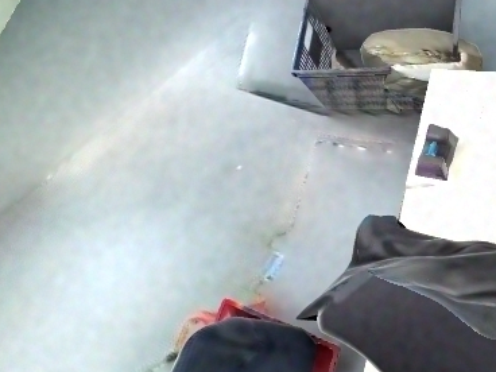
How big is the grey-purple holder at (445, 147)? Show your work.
Real size: about 12.3 cm
Edge pixels: (430, 177), (444, 128)
Apparent size = sqrt((444 - 430)^2 + (177 - 128)^2) = 51 px
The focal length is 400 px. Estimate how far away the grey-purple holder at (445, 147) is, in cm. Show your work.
Distance = focal length * real size / apparent size = 400 * 12.3 / 51 = 96.5 cm
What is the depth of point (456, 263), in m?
0.736
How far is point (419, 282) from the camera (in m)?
0.706
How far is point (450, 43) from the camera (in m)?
1.474
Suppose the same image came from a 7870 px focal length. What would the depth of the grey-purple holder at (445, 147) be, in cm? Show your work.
Distance = focal length * real size / apparent size = 7870 * 12.3 / 51 = 1898.1 cm
